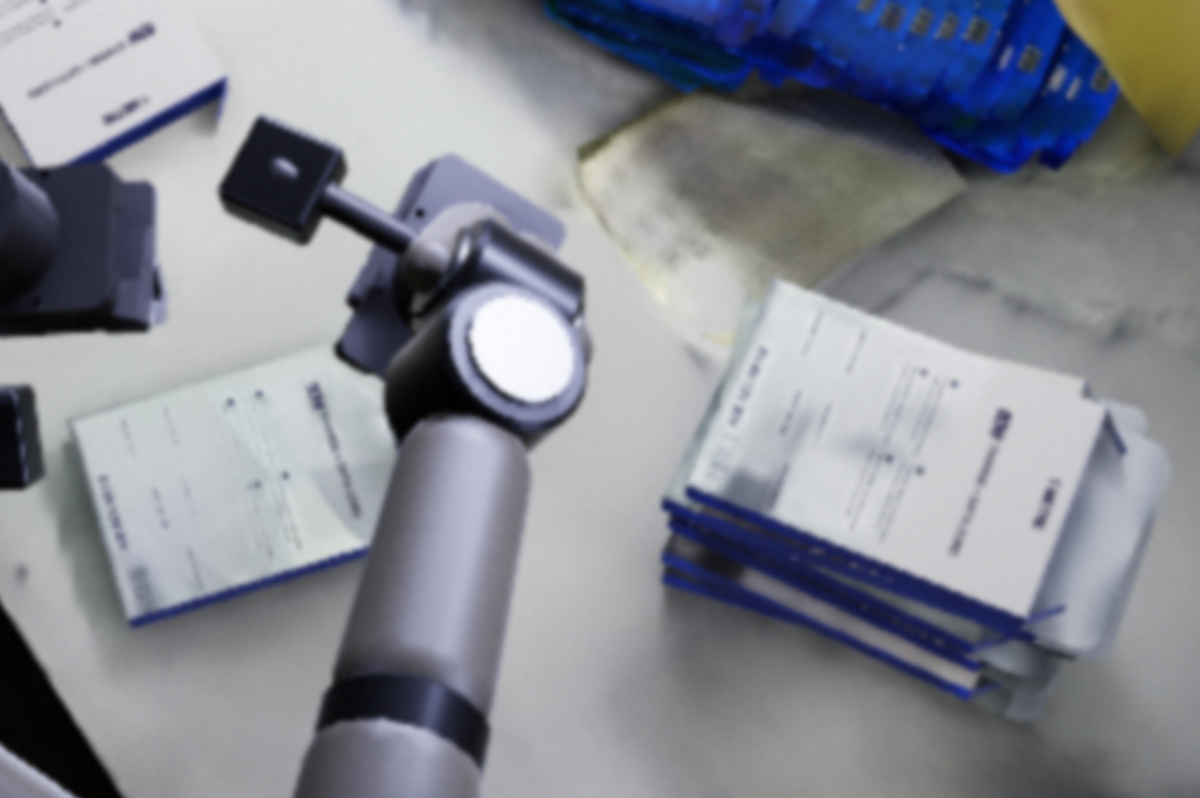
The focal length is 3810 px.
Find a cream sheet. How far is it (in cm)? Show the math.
Location: (771, 162)
Edges: (723, 91), (823, 279)
Size in the image = √((823 − 723)² + (279 − 91)²) = 213 px
True size ≈ 10.4 cm
Depth = focal length × true size / size in the image = 3810 × 10.4 / 213 = 186.0 cm
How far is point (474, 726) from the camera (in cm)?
138.7
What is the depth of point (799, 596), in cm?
170.7
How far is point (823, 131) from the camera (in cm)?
179.6
